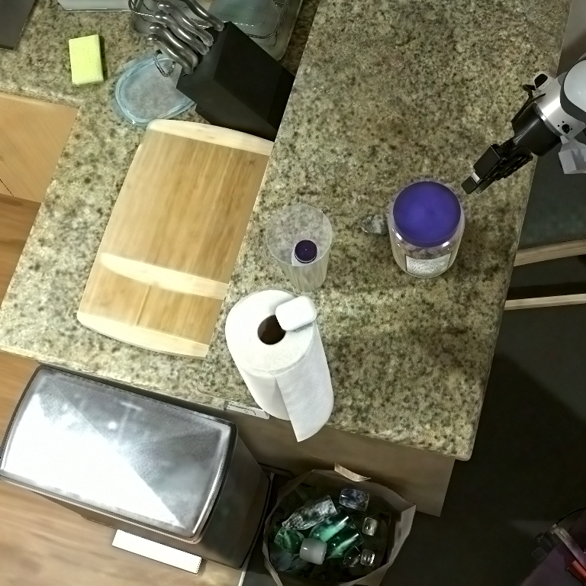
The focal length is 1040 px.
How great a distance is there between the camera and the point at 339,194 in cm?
195.0

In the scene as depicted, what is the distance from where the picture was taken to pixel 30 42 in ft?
7.473

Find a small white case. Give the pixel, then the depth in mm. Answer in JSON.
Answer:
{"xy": [289, 320], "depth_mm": 1558}

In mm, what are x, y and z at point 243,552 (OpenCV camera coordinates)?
(-123, 649, 2598)

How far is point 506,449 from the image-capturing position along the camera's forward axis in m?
2.707

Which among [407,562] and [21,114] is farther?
[407,562]

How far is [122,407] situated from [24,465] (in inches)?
9.17

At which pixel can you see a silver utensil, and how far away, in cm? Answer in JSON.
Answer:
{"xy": [376, 223], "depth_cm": 191.9}

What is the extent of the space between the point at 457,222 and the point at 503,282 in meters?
0.198

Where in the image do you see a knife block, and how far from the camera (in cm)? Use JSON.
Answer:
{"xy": [220, 85], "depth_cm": 197.5}

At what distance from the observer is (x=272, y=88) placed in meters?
2.083

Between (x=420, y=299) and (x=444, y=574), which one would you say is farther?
(x=444, y=574)

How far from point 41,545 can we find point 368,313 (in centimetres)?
134.4

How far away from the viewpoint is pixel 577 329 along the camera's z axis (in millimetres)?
2800

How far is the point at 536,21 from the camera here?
2039 millimetres

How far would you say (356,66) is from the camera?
6.699ft

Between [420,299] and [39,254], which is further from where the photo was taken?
[39,254]

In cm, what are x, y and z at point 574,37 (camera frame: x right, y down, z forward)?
(70.3, -64.1, 259.4)

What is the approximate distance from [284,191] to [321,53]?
0.311 metres

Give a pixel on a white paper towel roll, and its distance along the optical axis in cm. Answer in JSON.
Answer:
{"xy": [296, 378], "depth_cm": 158.7}

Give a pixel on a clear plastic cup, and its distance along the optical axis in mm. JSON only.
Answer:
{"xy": [309, 223], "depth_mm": 1797}

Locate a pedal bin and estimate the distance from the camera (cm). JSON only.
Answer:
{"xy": [182, 491], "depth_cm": 210.0}

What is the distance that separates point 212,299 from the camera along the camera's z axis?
6.572ft
